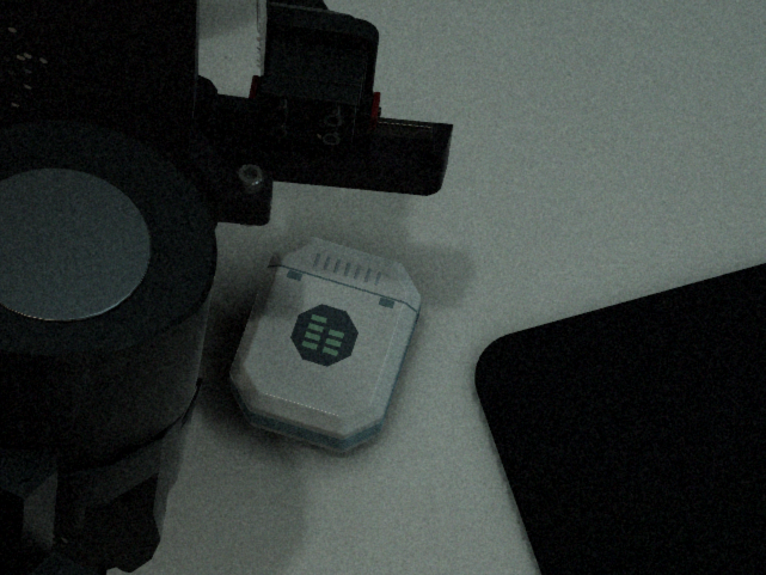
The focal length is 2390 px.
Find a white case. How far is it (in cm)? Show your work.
Location: (343, 348)
Opposite edges: (293, 438), (355, 249)
Span in the image = sqrt((355 - 293)^2 + (438 - 249)^2) = 199 px
True span ≈ 5.6 cm
Depth = focal length * true span / span in the image = 2390 * 5.6 / 199 = 67.3 cm
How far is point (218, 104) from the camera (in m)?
0.587
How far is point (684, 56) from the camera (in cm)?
72.5
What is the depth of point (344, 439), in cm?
65.9
